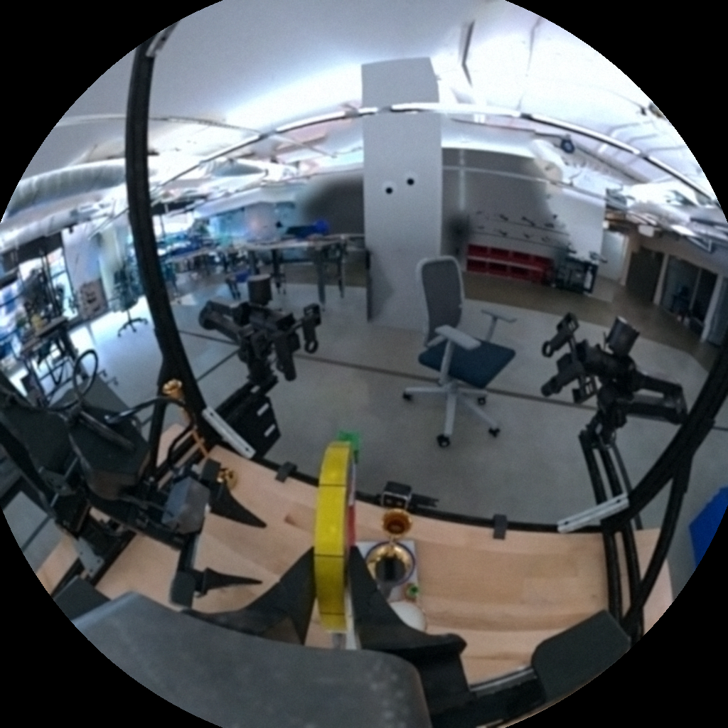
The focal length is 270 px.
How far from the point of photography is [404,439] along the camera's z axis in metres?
1.659

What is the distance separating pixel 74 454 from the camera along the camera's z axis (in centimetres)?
13.2

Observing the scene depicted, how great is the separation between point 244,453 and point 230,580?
0.344 m

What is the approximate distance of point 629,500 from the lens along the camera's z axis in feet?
0.823

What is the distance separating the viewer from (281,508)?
16.51 inches

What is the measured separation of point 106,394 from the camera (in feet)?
2.129

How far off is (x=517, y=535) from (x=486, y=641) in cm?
19.3

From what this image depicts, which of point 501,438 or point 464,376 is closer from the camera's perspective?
point 464,376

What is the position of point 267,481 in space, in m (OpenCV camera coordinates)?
(-0.189, 0.230, 0.470)

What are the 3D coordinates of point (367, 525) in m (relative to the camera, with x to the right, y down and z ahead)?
(0.005, 0.270, 0.394)

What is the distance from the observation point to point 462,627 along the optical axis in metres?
0.227

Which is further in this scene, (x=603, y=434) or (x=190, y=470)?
(x=603, y=434)

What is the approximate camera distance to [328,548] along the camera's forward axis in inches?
3.64

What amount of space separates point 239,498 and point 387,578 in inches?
13.90

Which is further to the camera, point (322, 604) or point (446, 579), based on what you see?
point (446, 579)

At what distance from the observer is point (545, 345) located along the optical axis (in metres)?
0.482

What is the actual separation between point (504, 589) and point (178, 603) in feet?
1.380
